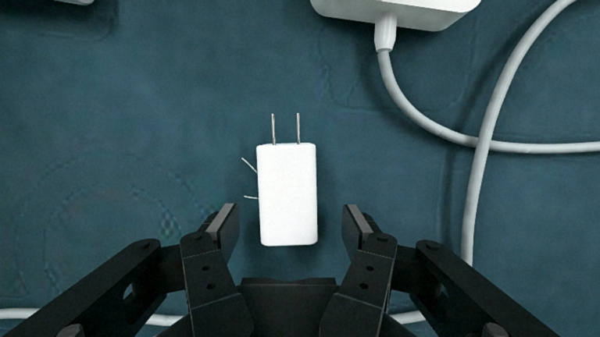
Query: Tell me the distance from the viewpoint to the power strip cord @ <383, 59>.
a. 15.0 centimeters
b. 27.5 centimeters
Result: a
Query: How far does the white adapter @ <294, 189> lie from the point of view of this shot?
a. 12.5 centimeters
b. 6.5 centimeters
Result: a
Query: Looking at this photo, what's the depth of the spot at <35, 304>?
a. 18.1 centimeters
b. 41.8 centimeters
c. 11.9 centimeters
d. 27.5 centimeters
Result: a
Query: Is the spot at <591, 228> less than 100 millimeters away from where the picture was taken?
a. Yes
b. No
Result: b
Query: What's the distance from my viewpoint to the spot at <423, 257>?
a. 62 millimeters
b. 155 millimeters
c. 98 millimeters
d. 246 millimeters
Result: c
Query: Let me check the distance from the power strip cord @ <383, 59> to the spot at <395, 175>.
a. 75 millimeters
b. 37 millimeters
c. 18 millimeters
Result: a
